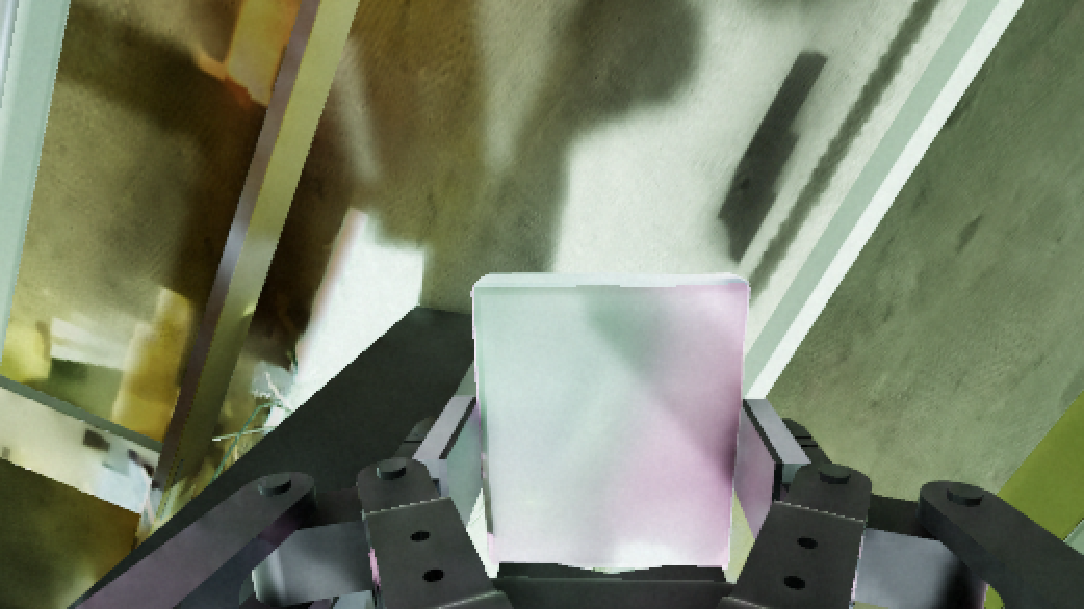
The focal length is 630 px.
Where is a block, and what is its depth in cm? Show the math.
Position in the image: (569, 427)
Edges: (610, 272), (610, 567)
Apparent size = 567 − 272 = 295 px
True size ≈ 7.2 cm
Distance = focal length × true size / apparent size = 630 × 7.2 / 295 = 15.4 cm
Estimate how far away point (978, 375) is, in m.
1.07
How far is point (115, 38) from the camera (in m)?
0.95
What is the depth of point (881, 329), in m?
1.05
